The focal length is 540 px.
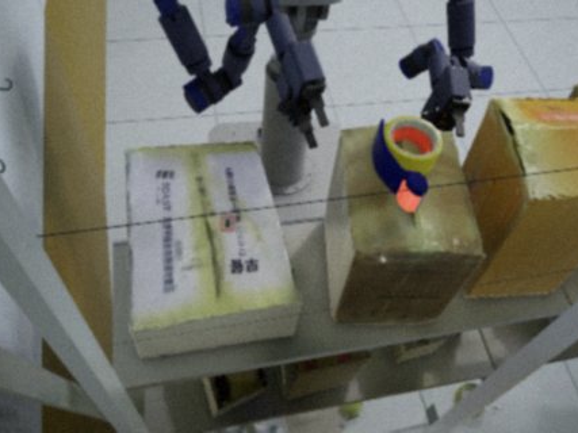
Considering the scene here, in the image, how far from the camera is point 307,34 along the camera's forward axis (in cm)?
152.9

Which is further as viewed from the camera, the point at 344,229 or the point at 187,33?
the point at 187,33

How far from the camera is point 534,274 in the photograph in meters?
1.03

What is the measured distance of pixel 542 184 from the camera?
0.83m

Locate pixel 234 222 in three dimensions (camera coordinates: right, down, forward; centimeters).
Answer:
(-9.8, 1.1, 98.5)

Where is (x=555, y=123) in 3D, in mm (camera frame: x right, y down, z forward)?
(428, -149, 873)

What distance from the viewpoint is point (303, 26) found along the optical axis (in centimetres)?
153.6

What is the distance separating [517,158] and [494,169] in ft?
0.26

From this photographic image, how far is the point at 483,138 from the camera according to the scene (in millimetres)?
968

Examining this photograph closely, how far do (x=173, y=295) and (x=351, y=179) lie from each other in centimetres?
35.1

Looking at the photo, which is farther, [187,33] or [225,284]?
[187,33]

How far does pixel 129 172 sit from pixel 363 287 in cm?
48.5

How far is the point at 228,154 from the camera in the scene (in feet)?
3.53

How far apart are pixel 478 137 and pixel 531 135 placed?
0.451ft

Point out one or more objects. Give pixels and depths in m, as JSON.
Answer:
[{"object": "white cardboard box", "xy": [233, 255], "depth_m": 0.946}]

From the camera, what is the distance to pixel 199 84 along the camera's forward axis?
4.447 feet

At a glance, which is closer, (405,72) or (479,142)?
(479,142)

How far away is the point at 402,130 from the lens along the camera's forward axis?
2.982 ft
